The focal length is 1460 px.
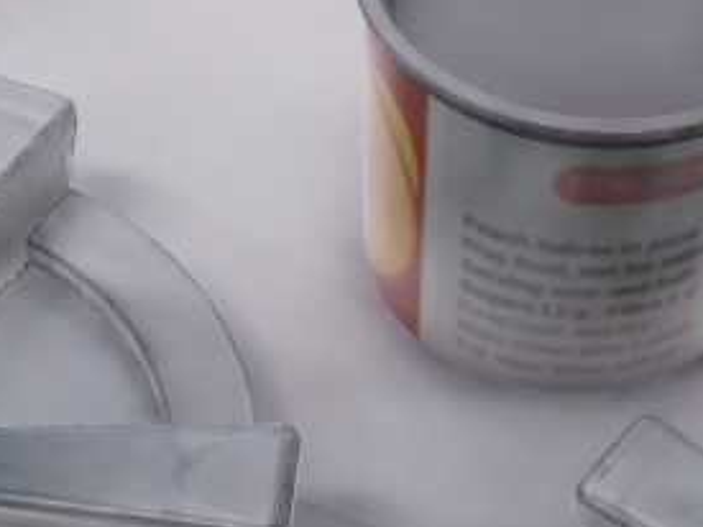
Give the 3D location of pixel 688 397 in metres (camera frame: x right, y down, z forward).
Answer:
(0.052, 0.021, 0.219)

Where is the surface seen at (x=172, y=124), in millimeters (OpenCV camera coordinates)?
(-31, -24, 259)

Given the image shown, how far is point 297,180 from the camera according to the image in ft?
0.820

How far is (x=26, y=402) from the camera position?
0.211 meters

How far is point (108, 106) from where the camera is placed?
0.861 ft

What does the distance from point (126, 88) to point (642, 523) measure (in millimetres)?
133

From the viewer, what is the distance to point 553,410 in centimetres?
21.8

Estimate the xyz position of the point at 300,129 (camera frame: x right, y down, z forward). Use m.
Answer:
(-0.009, -0.023, 0.258)

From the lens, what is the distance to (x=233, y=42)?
10.73 inches

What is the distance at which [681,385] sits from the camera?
220 millimetres

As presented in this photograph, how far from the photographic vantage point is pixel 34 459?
7.28 inches

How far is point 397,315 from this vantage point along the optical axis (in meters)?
0.229

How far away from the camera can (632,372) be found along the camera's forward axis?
0.712 feet
